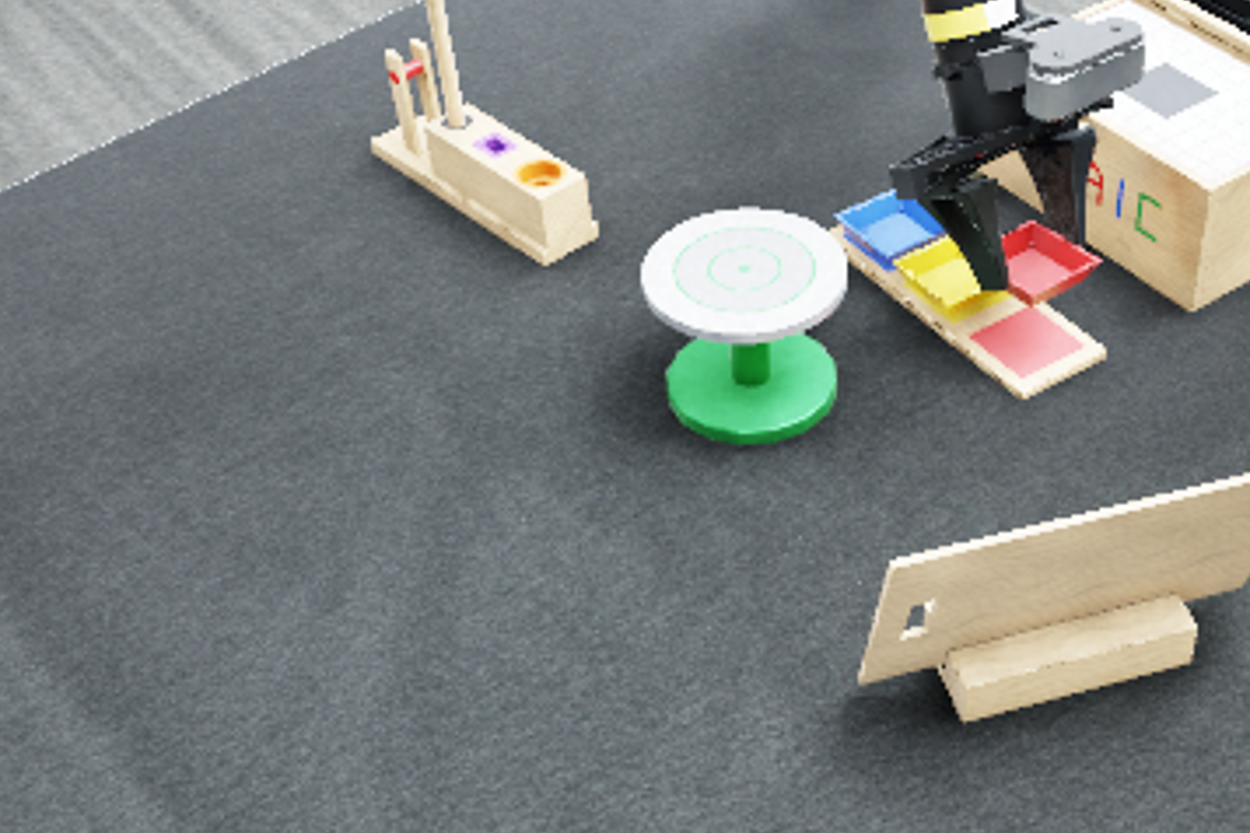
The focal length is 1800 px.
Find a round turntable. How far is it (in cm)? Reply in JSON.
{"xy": [737, 278], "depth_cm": 104.3}
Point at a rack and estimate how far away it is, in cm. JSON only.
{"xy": [481, 187], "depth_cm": 121.9}
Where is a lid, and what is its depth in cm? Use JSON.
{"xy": [1227, 523], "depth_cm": 88.7}
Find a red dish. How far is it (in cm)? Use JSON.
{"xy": [1062, 264], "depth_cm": 111.0}
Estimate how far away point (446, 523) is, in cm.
104.0
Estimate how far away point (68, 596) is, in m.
1.001
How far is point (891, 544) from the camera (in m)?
1.027
